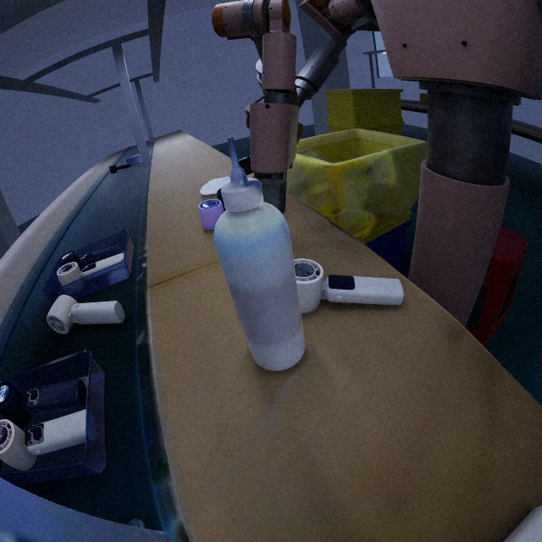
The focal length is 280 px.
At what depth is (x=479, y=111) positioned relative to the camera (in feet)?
0.912

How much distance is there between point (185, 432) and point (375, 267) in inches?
14.00

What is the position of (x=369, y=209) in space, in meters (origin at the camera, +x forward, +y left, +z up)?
(1.053, -0.395, 0.246)

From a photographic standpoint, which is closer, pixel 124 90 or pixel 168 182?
pixel 168 182

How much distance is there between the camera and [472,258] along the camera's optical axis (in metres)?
0.413

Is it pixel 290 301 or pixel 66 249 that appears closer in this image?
pixel 290 301

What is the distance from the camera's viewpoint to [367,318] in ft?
1.123

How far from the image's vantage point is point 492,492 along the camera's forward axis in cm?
13.6

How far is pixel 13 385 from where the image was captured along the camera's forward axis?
0.249 meters

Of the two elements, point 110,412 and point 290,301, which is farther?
point 110,412

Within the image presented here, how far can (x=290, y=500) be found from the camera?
0.185 meters

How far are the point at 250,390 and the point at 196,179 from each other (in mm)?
896

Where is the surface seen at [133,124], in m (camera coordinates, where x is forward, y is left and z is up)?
(1.448, 0.869, 0.922)

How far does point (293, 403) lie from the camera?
267mm

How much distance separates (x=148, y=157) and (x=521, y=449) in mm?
2006

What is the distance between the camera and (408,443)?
20.6 cm

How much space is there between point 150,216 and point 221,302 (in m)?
0.508
